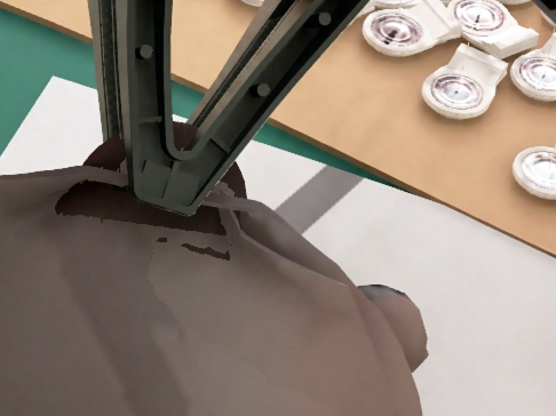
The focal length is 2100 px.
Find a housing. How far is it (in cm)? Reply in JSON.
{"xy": [413, 32], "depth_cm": 65.6}
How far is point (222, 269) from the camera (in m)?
0.436
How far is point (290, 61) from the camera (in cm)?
43.2
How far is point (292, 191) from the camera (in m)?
0.605
